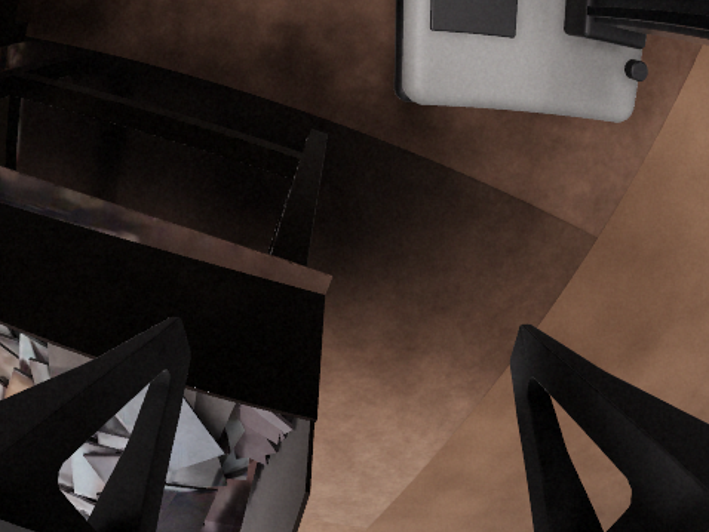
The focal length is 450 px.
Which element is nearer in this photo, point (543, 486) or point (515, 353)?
point (543, 486)

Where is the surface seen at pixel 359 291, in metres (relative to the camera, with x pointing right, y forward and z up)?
(0.013, 1.170, -0.065)

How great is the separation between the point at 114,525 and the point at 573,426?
1.750 metres

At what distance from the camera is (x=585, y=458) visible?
1.623 meters

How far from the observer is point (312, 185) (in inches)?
26.30

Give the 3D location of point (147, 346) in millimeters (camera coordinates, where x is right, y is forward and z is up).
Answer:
(-46, 93, -18)

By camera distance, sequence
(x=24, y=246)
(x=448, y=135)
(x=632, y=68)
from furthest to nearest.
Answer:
(x=448, y=135) → (x=632, y=68) → (x=24, y=246)

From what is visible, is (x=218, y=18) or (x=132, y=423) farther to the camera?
(x=218, y=18)

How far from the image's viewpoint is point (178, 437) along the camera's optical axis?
30.8 cm

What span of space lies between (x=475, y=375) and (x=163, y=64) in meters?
1.202

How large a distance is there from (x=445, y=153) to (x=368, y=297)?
1.383ft

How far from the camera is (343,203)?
1045mm

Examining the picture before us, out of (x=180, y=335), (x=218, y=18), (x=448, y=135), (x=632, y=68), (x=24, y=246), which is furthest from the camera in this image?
(x=448, y=135)

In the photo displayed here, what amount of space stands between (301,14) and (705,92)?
1.019m

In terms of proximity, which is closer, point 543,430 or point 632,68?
point 543,430

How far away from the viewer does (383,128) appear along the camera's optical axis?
3.132ft

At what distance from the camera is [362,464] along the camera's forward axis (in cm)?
156.4

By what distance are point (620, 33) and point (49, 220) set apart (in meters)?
0.822

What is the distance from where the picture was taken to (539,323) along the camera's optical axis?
1.238 meters

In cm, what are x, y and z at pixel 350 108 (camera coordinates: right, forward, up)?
(-0.8, 93.2, 33.6)

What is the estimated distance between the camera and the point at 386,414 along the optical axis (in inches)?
55.79

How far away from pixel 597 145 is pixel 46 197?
109.0 centimetres

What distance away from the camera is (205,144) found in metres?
0.730
